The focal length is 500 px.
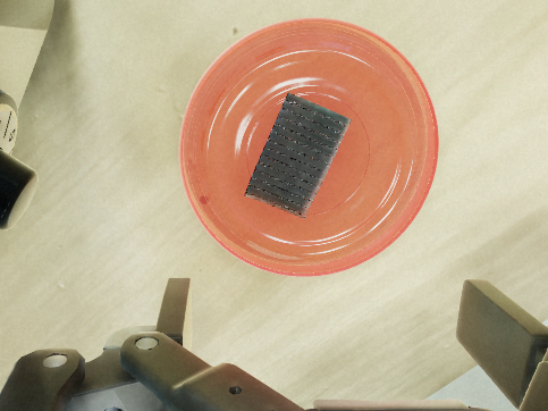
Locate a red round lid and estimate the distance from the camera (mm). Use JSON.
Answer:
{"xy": [340, 175], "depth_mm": 182}

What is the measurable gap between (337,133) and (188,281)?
0.239ft

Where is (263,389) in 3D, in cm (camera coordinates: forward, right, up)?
(8.8, -0.2, -3.3)

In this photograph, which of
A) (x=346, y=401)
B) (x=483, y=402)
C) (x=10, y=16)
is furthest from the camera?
(x=483, y=402)

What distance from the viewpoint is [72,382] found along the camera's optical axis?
0.312 feet

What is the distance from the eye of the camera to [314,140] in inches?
6.91

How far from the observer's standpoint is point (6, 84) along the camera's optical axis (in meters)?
0.14

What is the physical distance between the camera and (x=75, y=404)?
9.9 centimetres

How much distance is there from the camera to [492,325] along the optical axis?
0.470 feet

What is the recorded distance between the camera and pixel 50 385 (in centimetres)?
9.2

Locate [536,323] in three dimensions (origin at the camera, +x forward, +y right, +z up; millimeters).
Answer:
(132, 67, -30)

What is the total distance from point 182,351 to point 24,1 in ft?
0.34

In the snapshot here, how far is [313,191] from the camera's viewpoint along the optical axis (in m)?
0.18

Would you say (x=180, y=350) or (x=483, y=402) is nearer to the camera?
(x=180, y=350)

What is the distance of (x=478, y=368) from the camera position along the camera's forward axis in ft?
0.72

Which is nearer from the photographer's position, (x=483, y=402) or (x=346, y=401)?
(x=346, y=401)

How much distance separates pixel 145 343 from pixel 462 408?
66 millimetres
